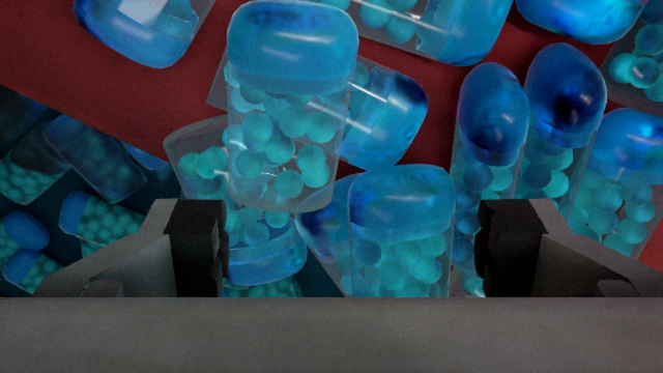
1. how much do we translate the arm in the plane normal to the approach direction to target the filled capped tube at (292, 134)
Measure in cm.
left 1.6 cm / up 0.1 cm
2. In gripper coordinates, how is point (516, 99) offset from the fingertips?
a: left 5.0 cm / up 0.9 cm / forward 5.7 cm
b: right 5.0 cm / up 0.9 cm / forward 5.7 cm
b
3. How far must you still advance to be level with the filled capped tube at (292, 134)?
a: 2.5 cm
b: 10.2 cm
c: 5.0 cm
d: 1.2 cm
c
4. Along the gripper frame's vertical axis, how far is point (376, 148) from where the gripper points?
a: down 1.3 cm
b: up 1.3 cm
a
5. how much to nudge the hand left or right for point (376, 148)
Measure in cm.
right 1.0 cm
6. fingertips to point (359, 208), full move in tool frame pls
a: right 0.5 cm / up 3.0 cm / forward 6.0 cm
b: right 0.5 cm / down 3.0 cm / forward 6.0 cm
b
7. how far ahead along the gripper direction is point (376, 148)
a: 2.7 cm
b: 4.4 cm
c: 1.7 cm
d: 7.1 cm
d
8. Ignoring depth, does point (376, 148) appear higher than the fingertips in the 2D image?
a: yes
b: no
a
